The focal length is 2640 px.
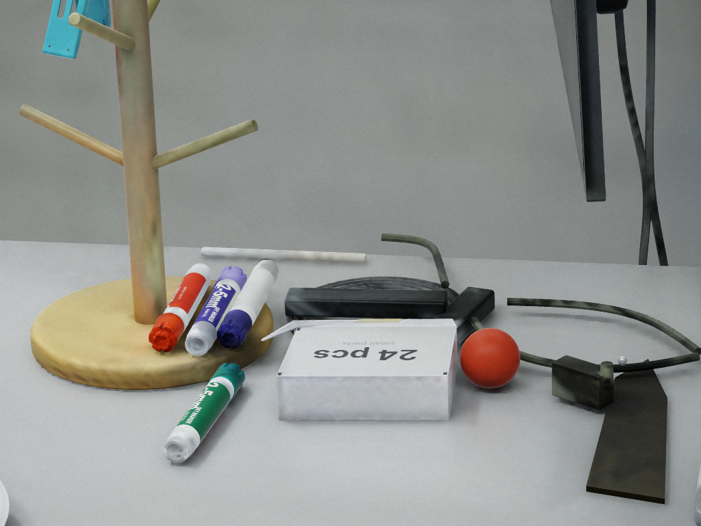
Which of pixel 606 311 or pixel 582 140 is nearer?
pixel 582 140

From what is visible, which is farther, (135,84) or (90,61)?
(90,61)

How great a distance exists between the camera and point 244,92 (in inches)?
100.06

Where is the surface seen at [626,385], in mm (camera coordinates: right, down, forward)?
(182, 80, 1735)

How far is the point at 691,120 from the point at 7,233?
2.267 ft

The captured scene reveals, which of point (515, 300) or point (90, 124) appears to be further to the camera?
point (90, 124)

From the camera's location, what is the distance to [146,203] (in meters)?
1.790

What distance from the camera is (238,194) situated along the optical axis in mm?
2583

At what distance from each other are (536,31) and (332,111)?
21.4 cm

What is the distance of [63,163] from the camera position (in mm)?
2603

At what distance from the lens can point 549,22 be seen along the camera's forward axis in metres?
2.463

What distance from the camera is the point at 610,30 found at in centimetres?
245.6

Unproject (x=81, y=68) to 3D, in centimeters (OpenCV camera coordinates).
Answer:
(-26.2, -18.8, 256.2)

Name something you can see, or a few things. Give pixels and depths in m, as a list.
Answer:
- blue clip (70, 36): 1.735 m
- red ball (488, 363): 1.723 m
- red marker (185, 297): 1.818 m
- green marker (186, 445): 1.648 m
- dark flat strip (628, 453): 1.642 m
- white box (347, 372): 1.700 m

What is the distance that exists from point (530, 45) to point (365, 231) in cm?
25.2

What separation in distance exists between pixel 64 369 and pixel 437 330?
25.2cm

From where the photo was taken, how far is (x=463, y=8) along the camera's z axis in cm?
247.2

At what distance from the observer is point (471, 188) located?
99.93 inches
